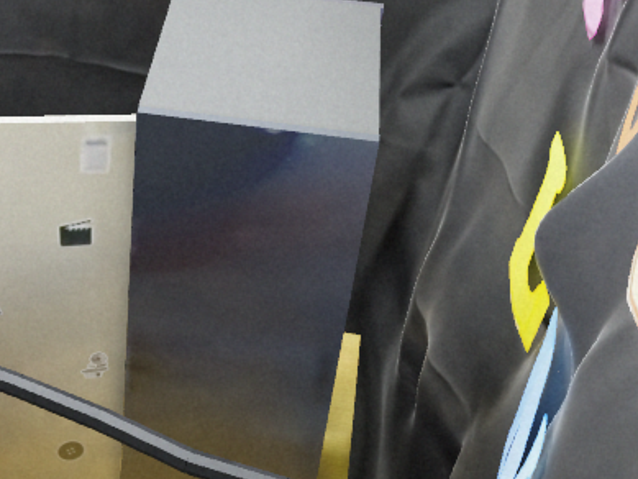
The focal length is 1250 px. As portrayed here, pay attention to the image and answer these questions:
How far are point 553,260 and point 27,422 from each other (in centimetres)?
81.1

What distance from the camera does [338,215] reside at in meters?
1.64

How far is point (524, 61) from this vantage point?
234.0 cm

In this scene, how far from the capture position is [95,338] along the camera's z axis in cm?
179.5

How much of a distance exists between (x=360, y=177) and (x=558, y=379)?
1.636ft

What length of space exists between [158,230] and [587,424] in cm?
59.2

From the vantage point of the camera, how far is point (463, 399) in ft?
7.82

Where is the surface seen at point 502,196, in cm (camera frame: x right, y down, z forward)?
(33.3, -7.9, 236.1)

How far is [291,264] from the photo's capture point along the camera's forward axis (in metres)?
1.69

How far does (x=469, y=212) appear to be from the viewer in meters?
2.50

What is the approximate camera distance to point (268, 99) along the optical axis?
1619 mm

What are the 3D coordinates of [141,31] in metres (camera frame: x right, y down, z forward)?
(-0.398, -0.467, 2.799)

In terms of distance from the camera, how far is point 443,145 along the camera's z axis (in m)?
2.68

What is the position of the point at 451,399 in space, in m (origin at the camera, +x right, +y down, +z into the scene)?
(0.248, 0.303, 2.417)

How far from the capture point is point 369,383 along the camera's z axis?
10.006 feet
